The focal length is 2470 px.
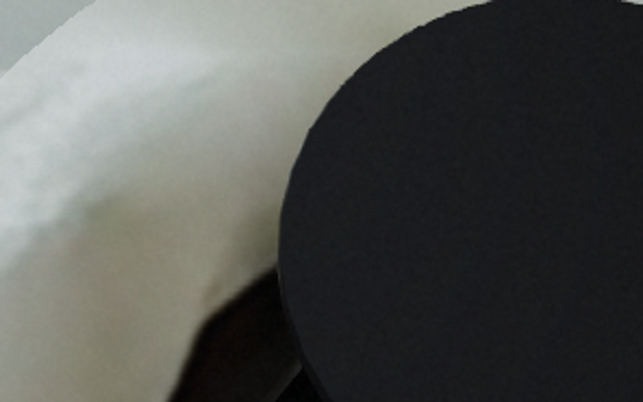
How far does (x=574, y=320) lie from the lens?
0.313 meters

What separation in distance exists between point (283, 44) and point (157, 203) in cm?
6.3

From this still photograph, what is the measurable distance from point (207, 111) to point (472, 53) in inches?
1.50

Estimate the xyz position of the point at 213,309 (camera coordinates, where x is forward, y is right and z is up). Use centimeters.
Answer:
(31.0, -1.4, -1.4)

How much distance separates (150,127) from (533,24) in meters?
0.053

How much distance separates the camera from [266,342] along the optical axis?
12.49 inches

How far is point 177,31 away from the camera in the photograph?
35.6cm

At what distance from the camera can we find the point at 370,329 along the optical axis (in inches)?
12.29

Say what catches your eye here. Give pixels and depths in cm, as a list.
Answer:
- disc [620, 370]: 31.0 cm

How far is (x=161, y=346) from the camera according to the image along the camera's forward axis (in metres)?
0.301

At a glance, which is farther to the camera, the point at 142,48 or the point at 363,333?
the point at 142,48

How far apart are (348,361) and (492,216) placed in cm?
2.8

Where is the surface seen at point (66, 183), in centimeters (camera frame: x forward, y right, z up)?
(31.0, -3.2, 0.2)

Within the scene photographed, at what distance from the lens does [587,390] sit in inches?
12.17

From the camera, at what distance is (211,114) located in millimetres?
341

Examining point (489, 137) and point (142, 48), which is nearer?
point (489, 137)

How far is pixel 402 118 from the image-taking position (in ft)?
1.066
